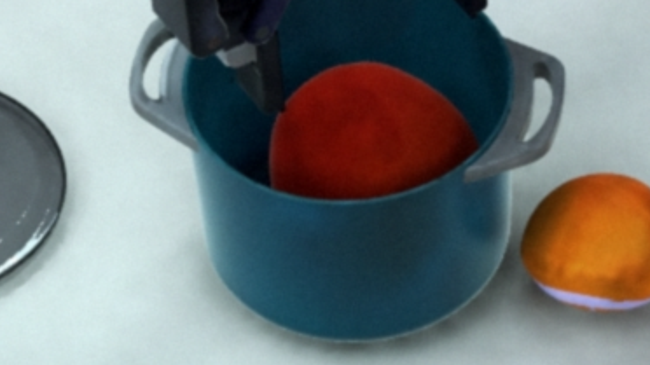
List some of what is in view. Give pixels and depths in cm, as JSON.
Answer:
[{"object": "orange toy", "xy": [626, 226], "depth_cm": 178.1}]

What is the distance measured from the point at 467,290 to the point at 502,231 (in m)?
0.02

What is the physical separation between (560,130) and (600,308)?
0.10 meters

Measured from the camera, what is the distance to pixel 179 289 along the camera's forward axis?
183.2cm

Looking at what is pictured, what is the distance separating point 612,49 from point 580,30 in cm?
1.5

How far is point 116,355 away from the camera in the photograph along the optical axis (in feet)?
5.94

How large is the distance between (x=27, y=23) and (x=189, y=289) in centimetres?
14.8

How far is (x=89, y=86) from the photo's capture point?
190.2cm

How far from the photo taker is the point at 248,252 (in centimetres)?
178.4

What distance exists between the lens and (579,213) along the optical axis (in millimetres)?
1786

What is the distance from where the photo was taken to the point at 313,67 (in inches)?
72.91

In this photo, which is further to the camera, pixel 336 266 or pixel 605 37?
pixel 605 37

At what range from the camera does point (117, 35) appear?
1.92 m

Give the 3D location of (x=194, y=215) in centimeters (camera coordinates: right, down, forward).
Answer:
(-4.6, 1.2, 185.5)

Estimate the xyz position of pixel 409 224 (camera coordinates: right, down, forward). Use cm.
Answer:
(2.8, 1.4, 175.9)

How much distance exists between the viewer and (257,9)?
1.71m
